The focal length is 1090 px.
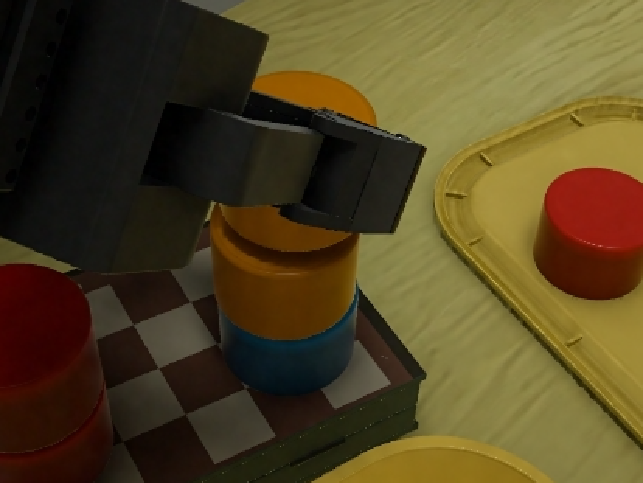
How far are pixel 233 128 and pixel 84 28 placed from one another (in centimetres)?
3.6

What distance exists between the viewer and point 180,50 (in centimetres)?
20.1

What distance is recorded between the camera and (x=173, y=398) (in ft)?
1.396

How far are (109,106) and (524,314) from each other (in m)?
0.333

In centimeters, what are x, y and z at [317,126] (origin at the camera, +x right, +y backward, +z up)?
(-0.1, -26.2, 2.8)

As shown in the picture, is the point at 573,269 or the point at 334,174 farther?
the point at 573,269

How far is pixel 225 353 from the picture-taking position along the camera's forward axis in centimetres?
43.0

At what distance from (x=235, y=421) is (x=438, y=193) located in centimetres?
19.2

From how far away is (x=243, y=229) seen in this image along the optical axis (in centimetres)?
36.9

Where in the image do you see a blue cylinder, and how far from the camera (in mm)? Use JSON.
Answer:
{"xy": [274, 367], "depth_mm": 413}

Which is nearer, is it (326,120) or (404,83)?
(326,120)

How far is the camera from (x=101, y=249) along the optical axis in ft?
0.676

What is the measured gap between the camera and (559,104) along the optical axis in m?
0.618

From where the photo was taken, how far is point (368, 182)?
0.918 ft

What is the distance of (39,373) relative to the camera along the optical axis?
0.342m

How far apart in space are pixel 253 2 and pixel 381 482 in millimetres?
376

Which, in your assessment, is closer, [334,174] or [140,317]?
[334,174]

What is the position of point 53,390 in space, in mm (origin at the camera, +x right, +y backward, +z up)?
(-85, -348, -47)

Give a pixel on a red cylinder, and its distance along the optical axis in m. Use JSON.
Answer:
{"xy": [581, 243], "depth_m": 0.486}
